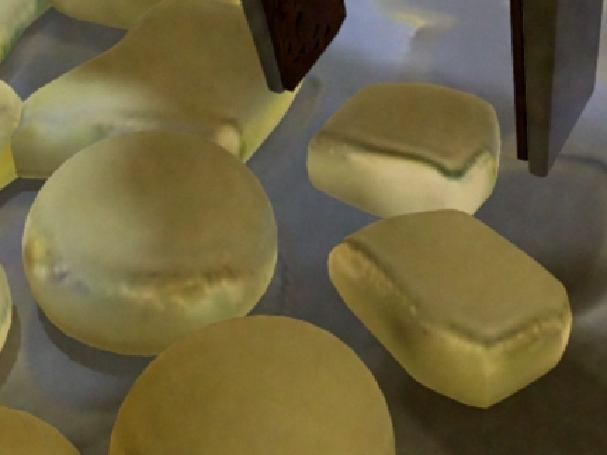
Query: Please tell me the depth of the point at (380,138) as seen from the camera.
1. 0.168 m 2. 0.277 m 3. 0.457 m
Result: 2
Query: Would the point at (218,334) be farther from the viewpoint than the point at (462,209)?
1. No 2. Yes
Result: 1
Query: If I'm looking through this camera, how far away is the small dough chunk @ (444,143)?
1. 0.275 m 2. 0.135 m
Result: 1
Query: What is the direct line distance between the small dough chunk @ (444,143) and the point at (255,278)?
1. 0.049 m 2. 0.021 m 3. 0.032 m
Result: 1
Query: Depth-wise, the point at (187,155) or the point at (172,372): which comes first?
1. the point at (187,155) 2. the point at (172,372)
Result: 2
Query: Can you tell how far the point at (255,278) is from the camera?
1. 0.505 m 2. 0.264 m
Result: 2
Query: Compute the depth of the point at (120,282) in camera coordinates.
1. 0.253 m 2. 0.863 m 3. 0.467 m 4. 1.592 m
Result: 1
